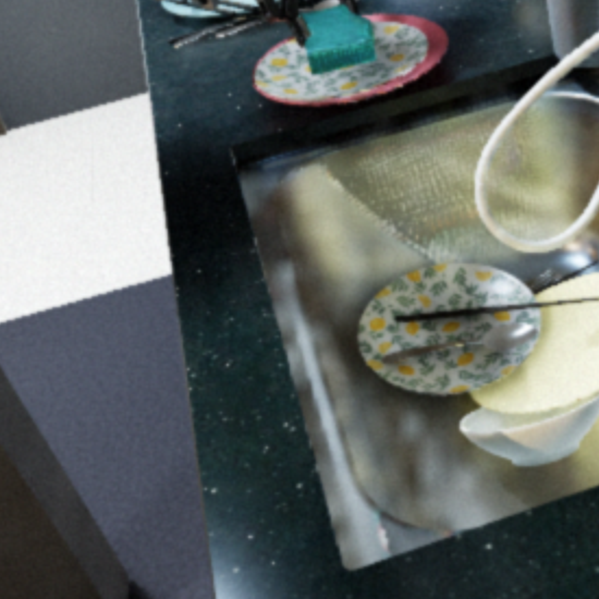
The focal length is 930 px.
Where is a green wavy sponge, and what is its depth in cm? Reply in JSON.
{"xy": [343, 42], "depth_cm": 97.3}
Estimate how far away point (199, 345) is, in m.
0.729
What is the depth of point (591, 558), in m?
0.523
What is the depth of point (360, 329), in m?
1.036
